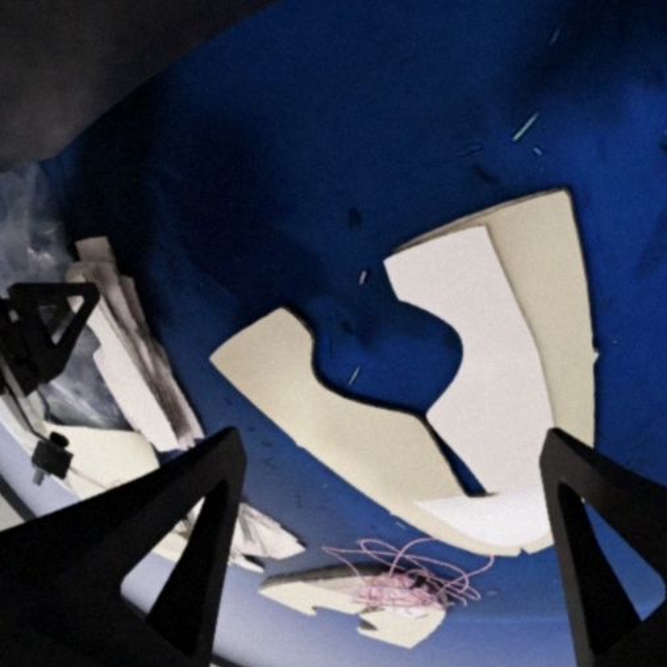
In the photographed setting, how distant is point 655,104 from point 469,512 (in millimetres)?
297

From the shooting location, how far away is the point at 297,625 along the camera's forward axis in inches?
28.76

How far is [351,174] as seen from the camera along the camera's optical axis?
0.612ft

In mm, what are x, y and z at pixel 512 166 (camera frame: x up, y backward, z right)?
(72, -156, 78)

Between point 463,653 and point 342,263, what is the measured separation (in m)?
0.740

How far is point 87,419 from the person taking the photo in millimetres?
457

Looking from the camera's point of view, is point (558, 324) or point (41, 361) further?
point (41, 361)

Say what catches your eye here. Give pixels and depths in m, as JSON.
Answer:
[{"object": "greyish-beige sheet", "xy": [121, 309], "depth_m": 0.299}]

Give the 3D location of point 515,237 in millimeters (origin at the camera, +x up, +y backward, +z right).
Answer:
(42, -168, 82)

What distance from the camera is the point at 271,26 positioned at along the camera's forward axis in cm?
15.9

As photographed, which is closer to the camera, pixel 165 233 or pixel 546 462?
pixel 546 462

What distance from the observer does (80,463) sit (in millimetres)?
461

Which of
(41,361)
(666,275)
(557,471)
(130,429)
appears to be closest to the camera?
(557,471)

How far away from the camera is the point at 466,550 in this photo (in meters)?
0.334

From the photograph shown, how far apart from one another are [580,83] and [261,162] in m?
0.162

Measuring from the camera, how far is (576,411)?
0.673 ft

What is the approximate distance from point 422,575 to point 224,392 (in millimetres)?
277

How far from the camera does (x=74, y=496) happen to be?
88.4 centimetres
